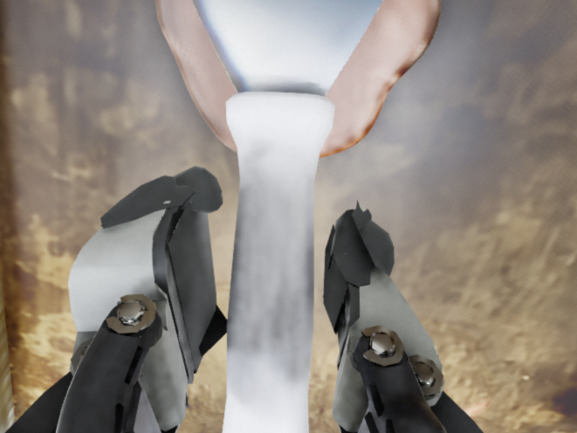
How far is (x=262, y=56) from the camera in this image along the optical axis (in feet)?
0.417

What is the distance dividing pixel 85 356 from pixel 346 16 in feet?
0.385

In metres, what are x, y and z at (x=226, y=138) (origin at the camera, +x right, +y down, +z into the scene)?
(-0.031, -0.039, 0.204)

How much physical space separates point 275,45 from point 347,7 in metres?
0.025

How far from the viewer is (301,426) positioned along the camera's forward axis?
11.8cm

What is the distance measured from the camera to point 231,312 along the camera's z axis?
119 millimetres

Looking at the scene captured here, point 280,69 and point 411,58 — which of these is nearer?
point 280,69

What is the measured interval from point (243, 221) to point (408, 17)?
12.3cm

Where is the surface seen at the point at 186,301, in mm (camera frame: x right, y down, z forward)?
(-26, 21, 100)

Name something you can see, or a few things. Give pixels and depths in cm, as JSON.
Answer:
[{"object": "white handled metal spatula", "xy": [314, 17], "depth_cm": 12.8}]

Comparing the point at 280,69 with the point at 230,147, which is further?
the point at 230,147

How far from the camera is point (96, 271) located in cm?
7.9

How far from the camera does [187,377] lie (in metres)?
0.108

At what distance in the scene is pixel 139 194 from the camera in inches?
3.56

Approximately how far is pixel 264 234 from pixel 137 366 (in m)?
0.056

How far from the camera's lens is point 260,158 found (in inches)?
4.64

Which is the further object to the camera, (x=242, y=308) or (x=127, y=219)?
(x=242, y=308)

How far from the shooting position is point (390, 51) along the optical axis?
184 mm
